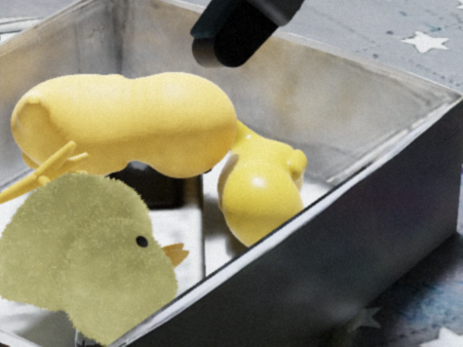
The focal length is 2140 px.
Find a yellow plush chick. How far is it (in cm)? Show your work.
Pixel: (58, 234)
Edges: (10, 302), (145, 203)
Size in the image = √((145 - 10)² + (302 - 203)²) = 167 px
Physical size ≈ 6.6 cm
Depth = focal length · physical size / size in the image = 2140 · 6.6 / 167 = 84.6 cm
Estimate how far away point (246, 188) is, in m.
0.911
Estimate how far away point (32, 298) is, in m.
0.840
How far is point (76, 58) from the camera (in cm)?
100.8
